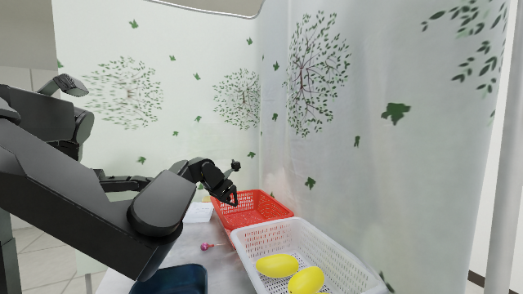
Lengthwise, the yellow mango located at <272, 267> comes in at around 12.0 centimetres.
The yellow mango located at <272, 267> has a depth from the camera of 52.5 centimetres.
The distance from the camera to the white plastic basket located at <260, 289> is 37.9 centimetres.
